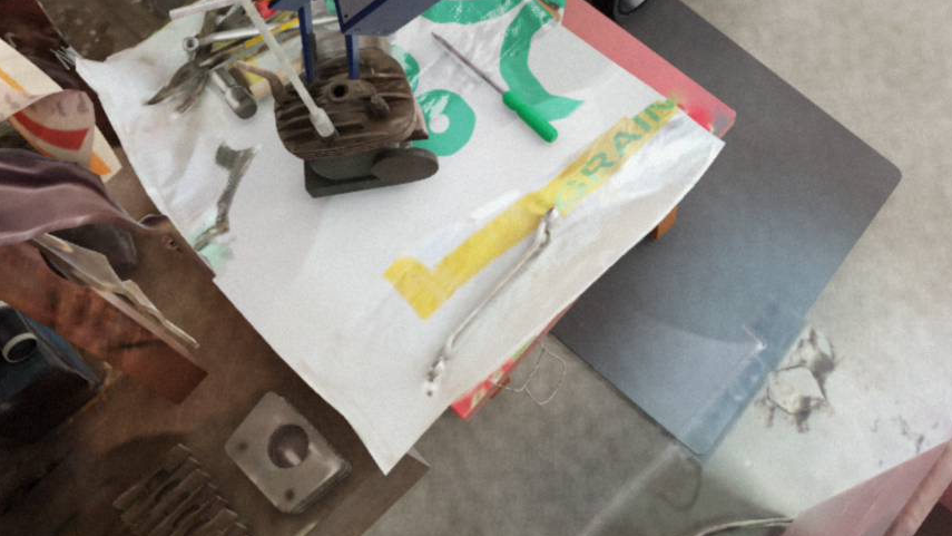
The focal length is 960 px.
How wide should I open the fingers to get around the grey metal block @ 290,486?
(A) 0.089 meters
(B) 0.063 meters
(A)
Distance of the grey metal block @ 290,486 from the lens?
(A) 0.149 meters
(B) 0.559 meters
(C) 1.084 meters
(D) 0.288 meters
(C)
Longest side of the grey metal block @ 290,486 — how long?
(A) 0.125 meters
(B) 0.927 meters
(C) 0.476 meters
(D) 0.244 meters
(A)
